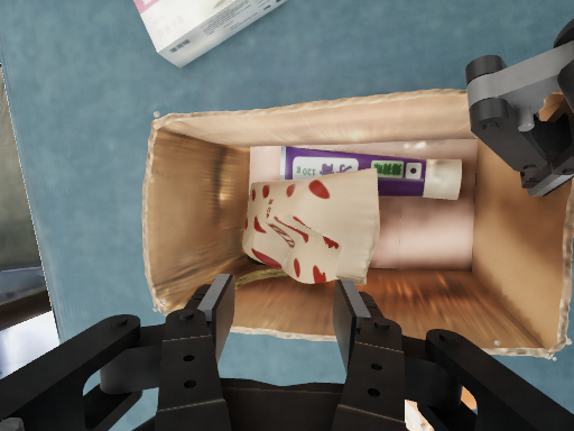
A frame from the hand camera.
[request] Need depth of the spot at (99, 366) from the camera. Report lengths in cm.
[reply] 9 cm
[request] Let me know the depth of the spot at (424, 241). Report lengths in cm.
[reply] 33 cm
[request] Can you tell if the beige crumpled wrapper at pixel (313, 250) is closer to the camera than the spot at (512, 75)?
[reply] no
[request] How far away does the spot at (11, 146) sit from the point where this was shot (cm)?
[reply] 136 cm
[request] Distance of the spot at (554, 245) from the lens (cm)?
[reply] 18 cm
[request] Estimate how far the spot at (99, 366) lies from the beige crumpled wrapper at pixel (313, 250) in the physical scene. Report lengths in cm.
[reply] 18 cm
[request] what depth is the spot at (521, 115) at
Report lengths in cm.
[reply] 12 cm
